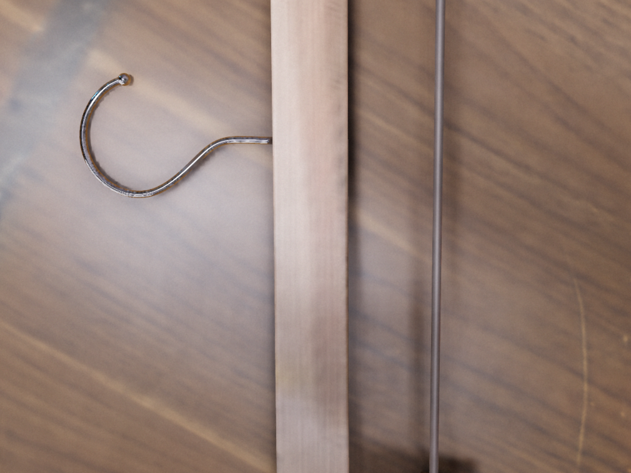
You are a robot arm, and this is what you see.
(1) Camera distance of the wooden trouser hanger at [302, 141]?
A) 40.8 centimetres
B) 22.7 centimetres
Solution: B
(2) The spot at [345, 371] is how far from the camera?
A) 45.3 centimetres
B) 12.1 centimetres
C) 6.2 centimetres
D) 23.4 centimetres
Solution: D
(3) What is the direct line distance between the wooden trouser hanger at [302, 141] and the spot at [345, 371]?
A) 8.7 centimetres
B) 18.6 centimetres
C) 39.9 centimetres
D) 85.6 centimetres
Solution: A
